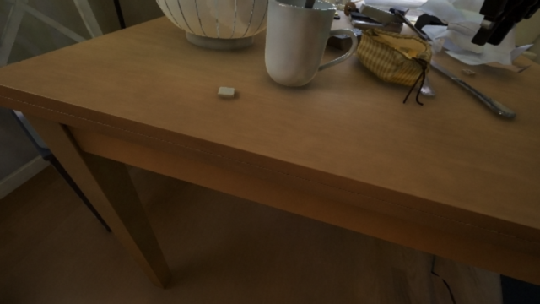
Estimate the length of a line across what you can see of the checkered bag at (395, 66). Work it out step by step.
Actual size ≈ 11.1 cm
Edges: (358, 59), (428, 73)
Size in pixels = √((428 - 358)² + (73 - 59)²) = 71 px
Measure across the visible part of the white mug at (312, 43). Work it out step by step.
Actual size ≈ 11.6 cm
Edges: (265, 43), (357, 43)
Size in pixels = 357 - 265 = 92 px
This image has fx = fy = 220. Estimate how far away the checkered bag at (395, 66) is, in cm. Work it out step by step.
Depth = focal length × actual size / size in pixels = 220 × 11.1 / 71 = 34.4 cm
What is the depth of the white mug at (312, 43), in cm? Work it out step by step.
Depth = focal length × actual size / size in pixels = 220 × 11.6 / 92 = 27.7 cm
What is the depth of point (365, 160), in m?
0.22
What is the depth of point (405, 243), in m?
0.27
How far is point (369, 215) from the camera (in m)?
0.25
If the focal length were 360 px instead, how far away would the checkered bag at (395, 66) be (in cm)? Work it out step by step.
Depth = focal length × actual size / size in pixels = 360 × 11.1 / 71 = 56.3 cm
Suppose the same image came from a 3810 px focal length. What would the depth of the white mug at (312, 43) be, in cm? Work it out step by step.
Depth = focal length × actual size / size in pixels = 3810 × 11.6 / 92 = 480.4 cm
